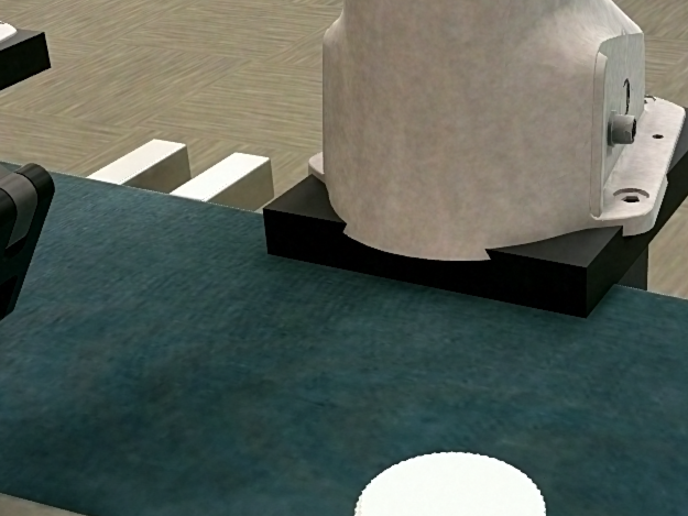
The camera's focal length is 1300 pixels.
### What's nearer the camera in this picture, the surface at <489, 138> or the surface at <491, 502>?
surface at <491, 502>

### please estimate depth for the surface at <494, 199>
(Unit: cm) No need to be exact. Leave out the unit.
58

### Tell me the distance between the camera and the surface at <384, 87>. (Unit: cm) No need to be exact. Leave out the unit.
58

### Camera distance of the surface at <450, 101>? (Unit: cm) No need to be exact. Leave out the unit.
57

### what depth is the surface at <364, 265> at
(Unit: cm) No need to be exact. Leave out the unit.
63

